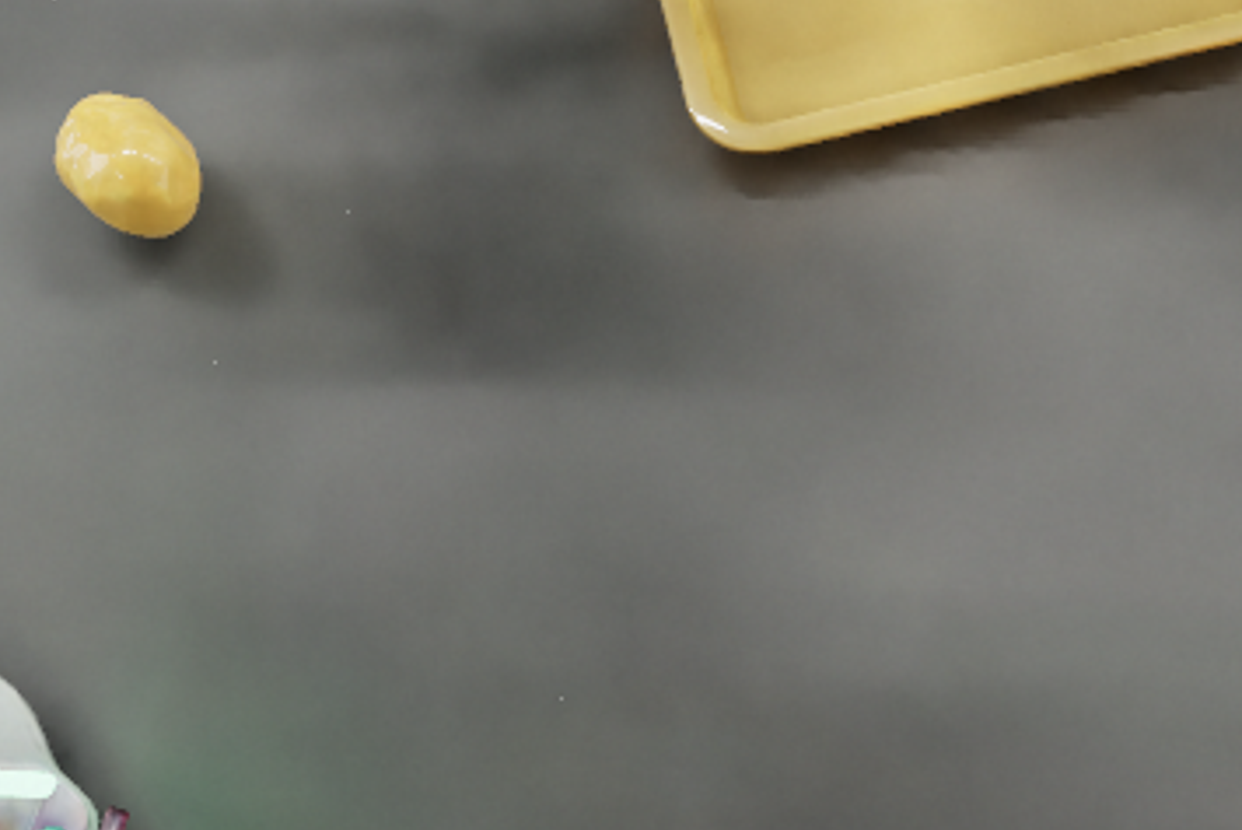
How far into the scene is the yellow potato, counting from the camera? 0.894 meters
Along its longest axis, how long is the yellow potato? 0.081 meters
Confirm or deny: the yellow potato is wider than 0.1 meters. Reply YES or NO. NO
